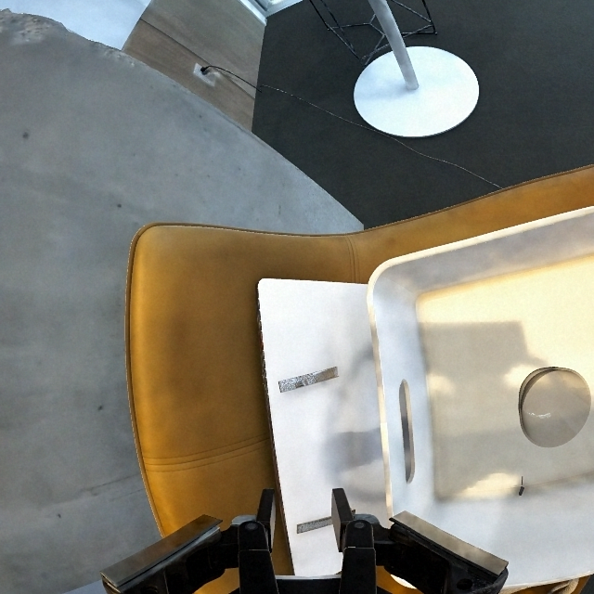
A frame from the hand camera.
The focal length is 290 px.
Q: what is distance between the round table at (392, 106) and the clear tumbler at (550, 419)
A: 128.9 cm
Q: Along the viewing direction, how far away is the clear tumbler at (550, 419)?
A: 20.9 cm
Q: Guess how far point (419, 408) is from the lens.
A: 26.8 cm
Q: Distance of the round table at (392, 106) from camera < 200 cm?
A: yes
